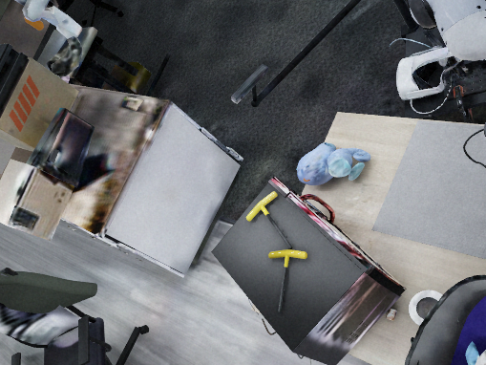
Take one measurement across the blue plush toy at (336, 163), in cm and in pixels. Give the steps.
Physical span ≈ 22.6 cm
Edges: (298, 163), (363, 163)
Span in pixels = 363 - 298 = 65 px
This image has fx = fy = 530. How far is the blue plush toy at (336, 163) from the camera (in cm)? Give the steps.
Distance = focal length · physical span / span in pixels = 530 · 22.6 / 65 = 184.3 cm
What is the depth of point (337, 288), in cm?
146.4
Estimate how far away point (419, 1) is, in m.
1.344
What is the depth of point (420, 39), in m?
2.056
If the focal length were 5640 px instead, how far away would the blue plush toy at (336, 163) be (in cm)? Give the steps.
Distance = focal length · physical span / span in pixels = 5640 · 22.6 / 65 = 1961.0 cm
